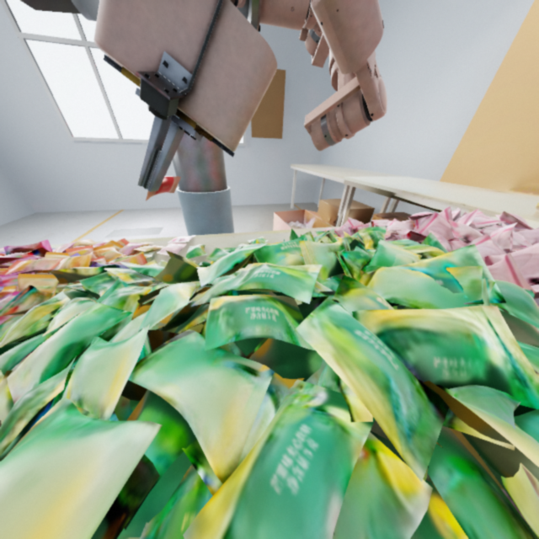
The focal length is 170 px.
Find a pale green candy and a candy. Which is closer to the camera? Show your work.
Pale green candy: at (221, 408), depth: about 7.9 cm
Candy: at (129, 248), depth: about 36.1 cm
Comparison: 7.9 < 36.1
Closer to the camera: pale green candy
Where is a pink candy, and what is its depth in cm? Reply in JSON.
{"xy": [504, 216], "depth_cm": 28.8}
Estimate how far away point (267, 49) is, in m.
0.17
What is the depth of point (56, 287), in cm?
26.0
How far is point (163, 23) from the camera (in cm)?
15.4
